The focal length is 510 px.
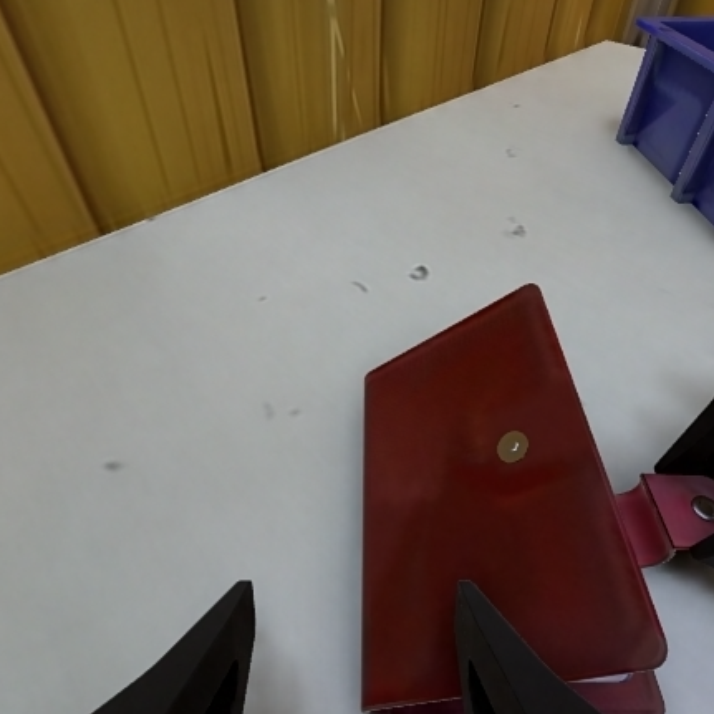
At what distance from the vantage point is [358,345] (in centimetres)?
23.7

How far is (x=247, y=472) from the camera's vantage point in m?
0.192

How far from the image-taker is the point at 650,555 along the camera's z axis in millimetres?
163

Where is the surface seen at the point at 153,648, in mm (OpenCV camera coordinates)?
(-60, 86, 153)

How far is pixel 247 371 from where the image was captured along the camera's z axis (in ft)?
0.745

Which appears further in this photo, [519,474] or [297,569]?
[297,569]

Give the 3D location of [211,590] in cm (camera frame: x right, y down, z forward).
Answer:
(-4.6, 7.4, 16.4)

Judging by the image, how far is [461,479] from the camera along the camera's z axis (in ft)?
0.463

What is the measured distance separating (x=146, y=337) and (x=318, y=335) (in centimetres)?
8.2

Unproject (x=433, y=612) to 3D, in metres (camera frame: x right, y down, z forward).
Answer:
(0.019, 0.063, 0.126)

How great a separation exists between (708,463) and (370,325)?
0.475 ft

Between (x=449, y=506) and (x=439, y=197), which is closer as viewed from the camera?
(x=449, y=506)

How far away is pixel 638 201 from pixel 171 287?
11.54 inches

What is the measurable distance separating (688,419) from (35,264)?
0.334m

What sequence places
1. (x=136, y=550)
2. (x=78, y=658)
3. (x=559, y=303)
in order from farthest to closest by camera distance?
(x=559, y=303), (x=136, y=550), (x=78, y=658)

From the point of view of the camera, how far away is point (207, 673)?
3.31 inches

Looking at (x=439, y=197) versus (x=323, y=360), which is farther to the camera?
(x=439, y=197)

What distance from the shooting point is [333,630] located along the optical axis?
0.509ft

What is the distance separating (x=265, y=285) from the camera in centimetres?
26.9

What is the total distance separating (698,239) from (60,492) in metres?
0.346

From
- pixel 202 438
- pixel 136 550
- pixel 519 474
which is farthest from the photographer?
pixel 202 438

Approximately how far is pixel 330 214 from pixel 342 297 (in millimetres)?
81

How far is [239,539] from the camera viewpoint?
0.574 feet
